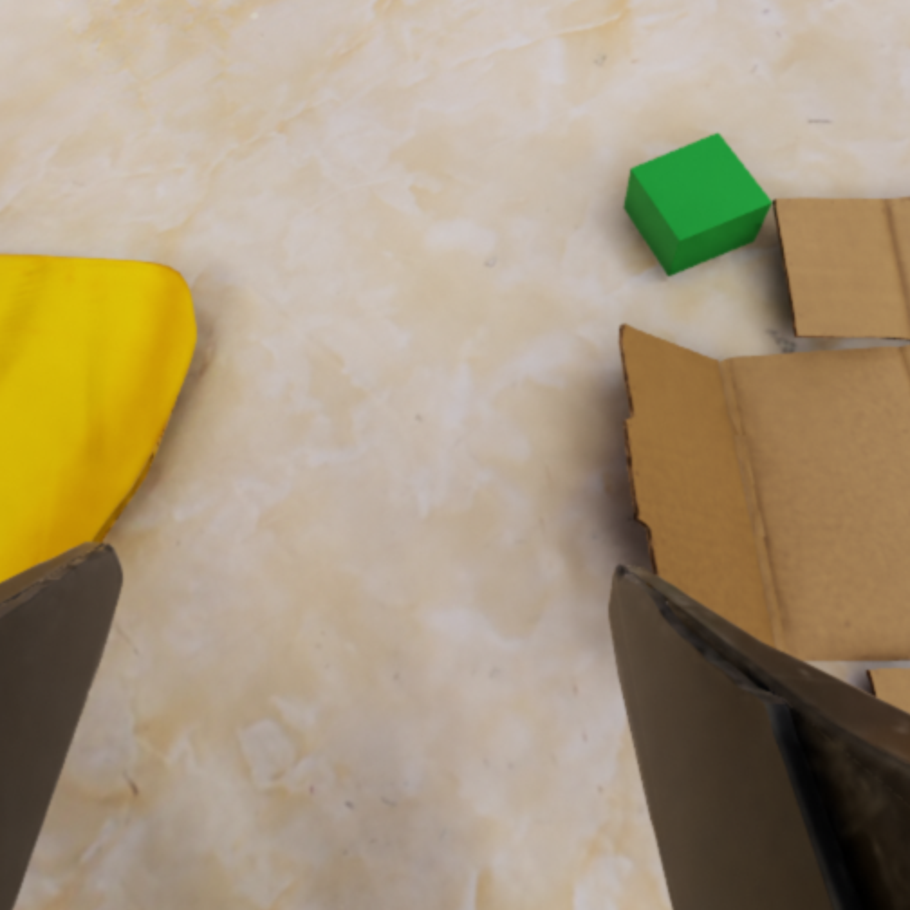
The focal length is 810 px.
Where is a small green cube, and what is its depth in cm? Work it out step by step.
Location: (677, 219)
Edge pixels: (675, 150), (719, 256)
Size in the image = √((719 − 675)² + (256 − 150)²) = 115 px
Physical size ≈ 3.8 cm
Depth = focal length × physical size ÷ size in the image = 810 × 3.8 ÷ 115 = 26.8 cm
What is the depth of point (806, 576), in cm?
22.5
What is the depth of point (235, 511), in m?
0.264
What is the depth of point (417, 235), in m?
0.298
